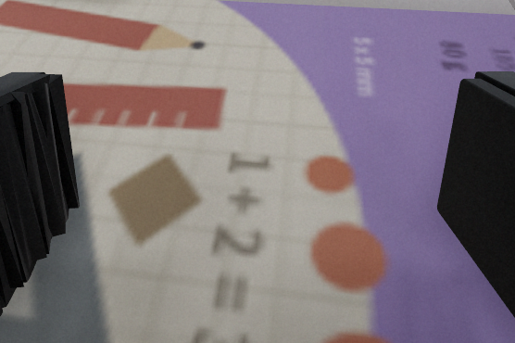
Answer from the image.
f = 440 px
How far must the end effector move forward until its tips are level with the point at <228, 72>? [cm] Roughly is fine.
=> 6
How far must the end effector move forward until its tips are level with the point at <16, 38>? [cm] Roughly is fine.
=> 8
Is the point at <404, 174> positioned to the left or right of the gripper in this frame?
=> right
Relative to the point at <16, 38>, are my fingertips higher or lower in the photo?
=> lower
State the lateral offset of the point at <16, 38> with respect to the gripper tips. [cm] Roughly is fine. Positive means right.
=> -9
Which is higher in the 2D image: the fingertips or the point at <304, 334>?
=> the fingertips
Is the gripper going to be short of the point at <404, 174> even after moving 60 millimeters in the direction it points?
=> no
